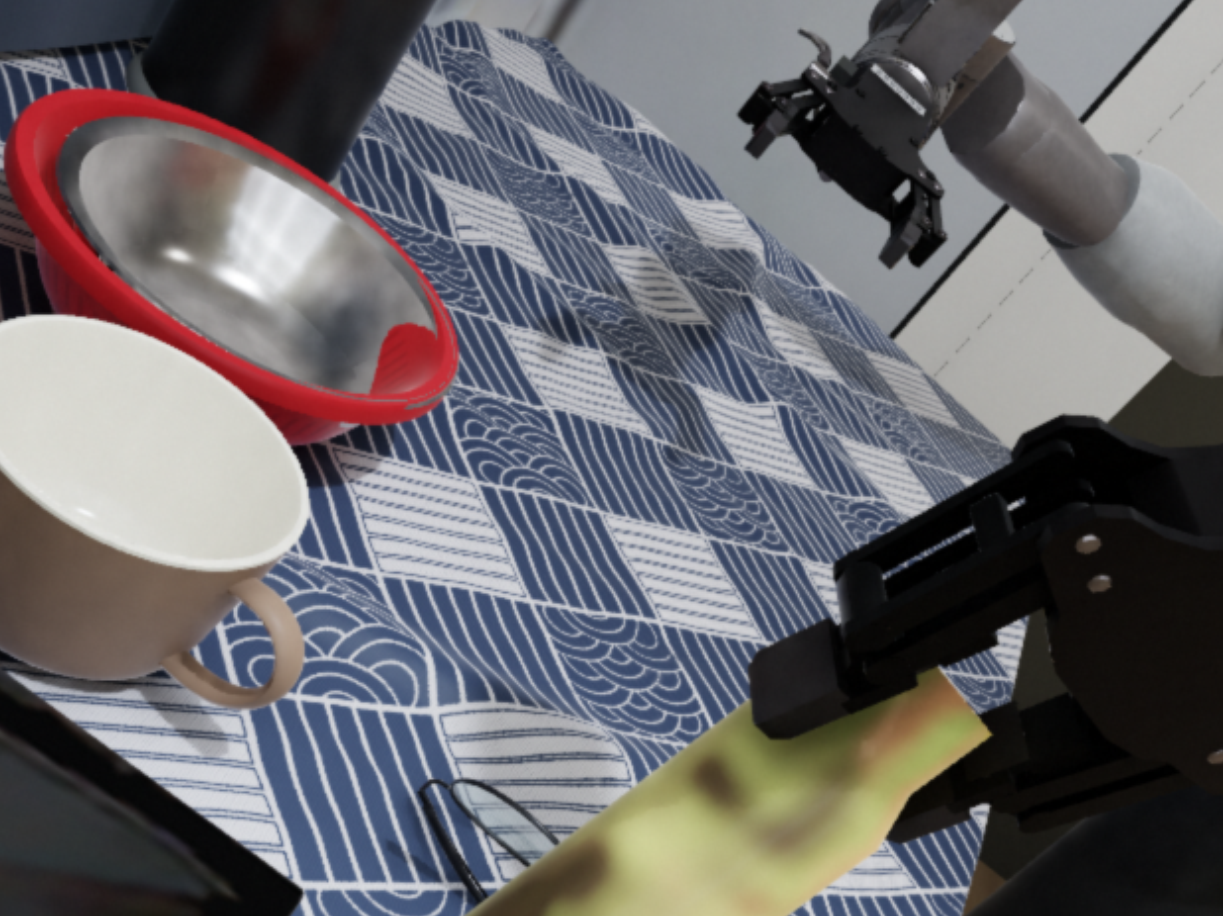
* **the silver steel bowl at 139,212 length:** 6 in
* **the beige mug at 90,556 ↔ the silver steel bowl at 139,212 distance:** 11 in
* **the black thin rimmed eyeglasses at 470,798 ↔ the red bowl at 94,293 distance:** 8 in
